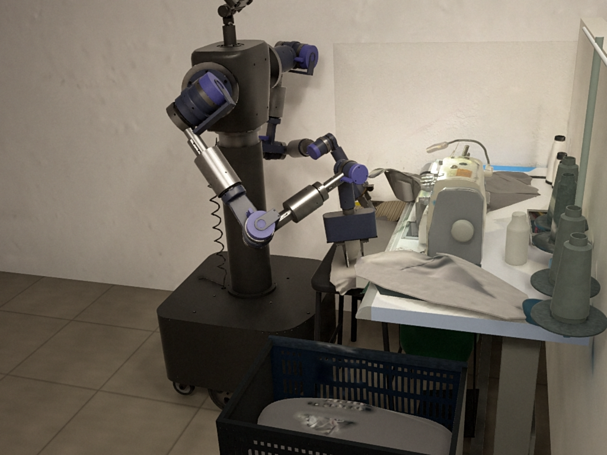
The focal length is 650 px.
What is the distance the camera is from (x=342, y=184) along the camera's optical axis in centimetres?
193.6

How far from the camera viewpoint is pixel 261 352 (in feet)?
5.88

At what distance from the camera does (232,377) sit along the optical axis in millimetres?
2334

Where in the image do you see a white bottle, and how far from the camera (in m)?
(517, 230), 1.741 m

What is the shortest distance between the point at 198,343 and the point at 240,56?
101.1 cm

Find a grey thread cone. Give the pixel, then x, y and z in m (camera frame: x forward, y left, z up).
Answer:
[569, 276], at (1.220, -0.502, -0.092)

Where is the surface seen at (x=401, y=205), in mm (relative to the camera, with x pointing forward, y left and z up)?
(2712, -408, 93)

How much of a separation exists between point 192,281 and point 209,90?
104.0cm

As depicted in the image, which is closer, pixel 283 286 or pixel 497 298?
pixel 497 298

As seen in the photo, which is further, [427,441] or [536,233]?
[536,233]

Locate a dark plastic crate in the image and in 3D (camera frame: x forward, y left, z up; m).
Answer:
(235, 432), at (1.534, 0.162, -0.485)

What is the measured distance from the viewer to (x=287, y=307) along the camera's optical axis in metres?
2.35

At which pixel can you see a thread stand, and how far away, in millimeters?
(593, 97), 1335 millimeters

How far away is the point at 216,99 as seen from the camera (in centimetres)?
174.2

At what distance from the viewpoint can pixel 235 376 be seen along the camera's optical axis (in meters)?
2.33

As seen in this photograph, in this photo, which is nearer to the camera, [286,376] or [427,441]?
[427,441]

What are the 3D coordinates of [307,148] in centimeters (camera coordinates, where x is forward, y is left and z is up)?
(237.4, -1.4, 29.0)

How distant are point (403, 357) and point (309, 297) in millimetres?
731

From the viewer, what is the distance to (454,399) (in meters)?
1.74

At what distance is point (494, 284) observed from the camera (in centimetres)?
162.9

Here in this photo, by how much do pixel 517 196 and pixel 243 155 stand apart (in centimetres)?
96.4
